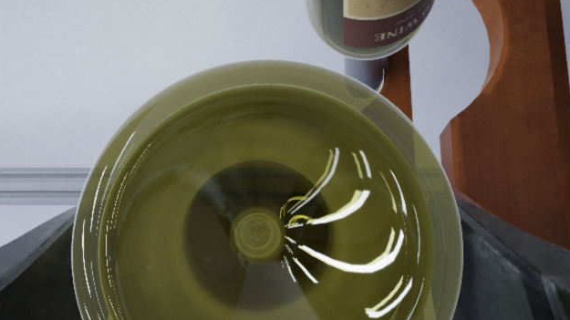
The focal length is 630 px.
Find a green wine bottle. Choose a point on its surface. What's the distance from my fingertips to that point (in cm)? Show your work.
Where the fingertips would meet: at (265, 181), depth ≈ 14.2 cm
Green wine bottle: at (317, 232), depth ≈ 12.6 cm
Ahead = object depth - fingertip depth = 12.6 - 14.2 = -1.6 cm
Right of the fingertips ≈ 1.0 cm
Down from the fingertips ≈ 1.2 cm
Straight-line distance = √(ahead² + right² + down²) = √((-1.6)² + 1.0² + 1.2²) = 2.2 cm
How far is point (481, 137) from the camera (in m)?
0.218
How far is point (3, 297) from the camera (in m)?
0.093
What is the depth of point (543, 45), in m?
0.224
